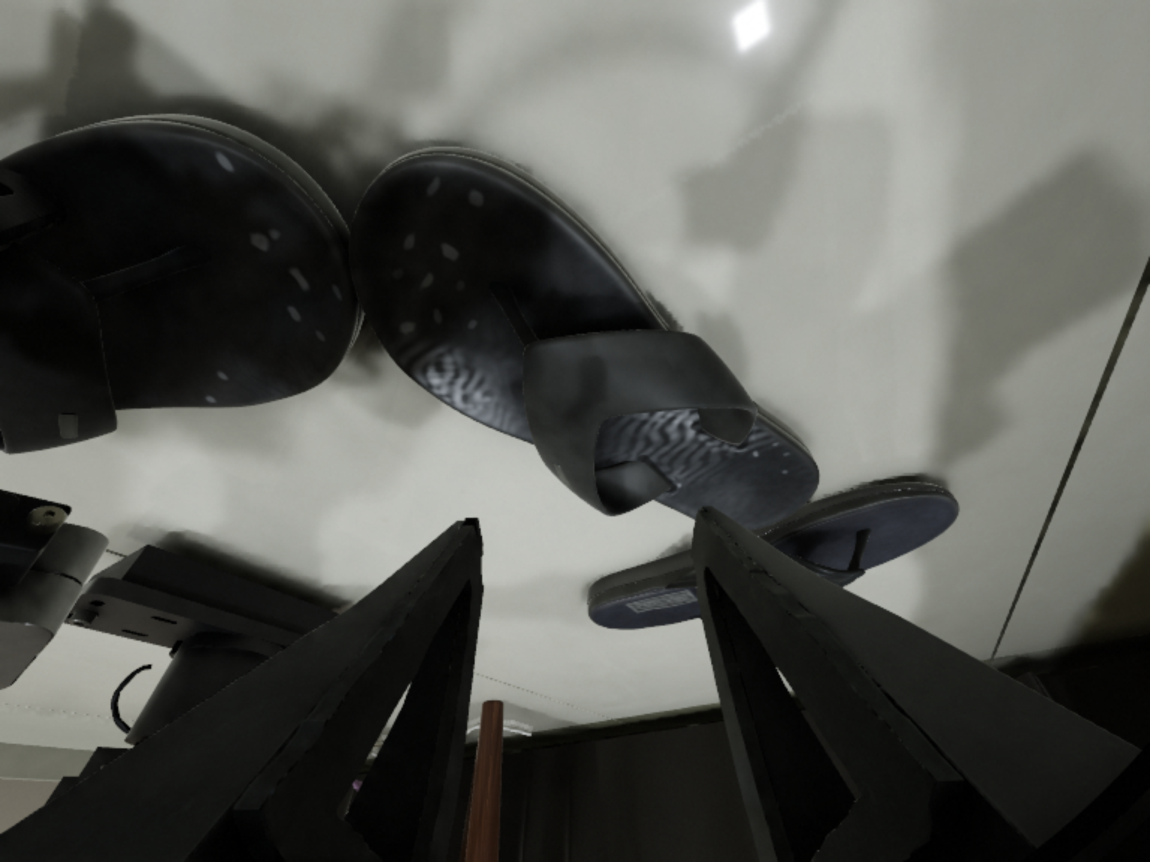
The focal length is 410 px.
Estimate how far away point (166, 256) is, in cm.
13.2
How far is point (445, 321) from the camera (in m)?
0.161
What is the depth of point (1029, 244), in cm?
16.4
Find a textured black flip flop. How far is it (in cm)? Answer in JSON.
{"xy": [464, 229], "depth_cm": 13.5}
